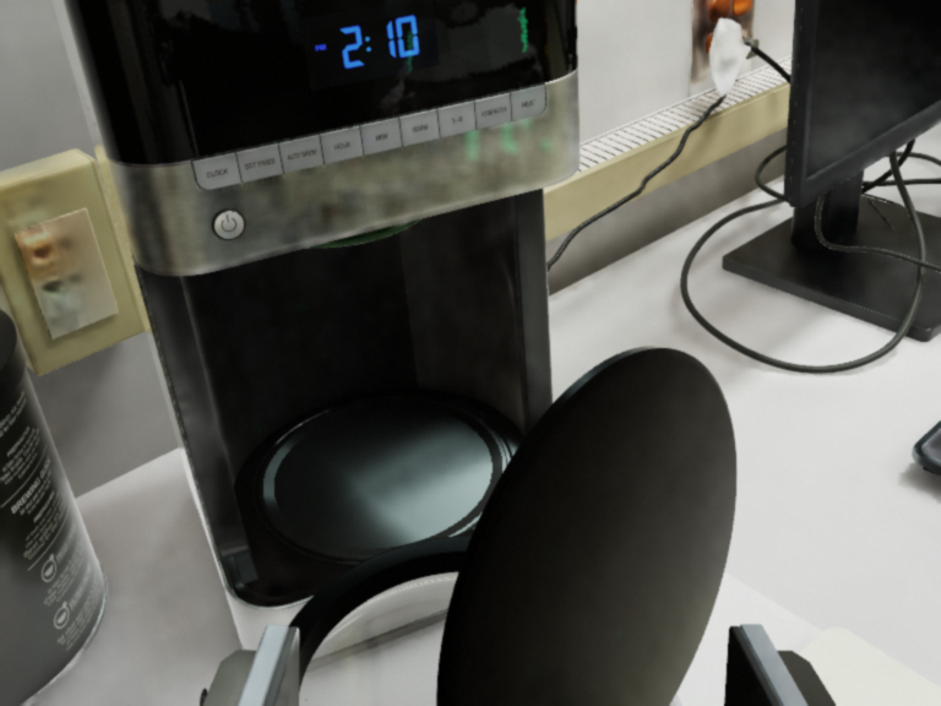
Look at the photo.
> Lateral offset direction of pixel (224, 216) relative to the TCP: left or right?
Left
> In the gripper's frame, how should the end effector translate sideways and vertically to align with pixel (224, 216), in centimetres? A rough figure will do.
Left by 10 cm / up by 8 cm
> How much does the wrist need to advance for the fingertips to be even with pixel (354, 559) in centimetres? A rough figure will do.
28 cm
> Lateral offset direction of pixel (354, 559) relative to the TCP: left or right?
Left
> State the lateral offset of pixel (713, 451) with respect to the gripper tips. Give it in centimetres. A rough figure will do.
Right by 5 cm
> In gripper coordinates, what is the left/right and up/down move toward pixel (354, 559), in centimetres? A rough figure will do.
Left by 7 cm / down by 10 cm
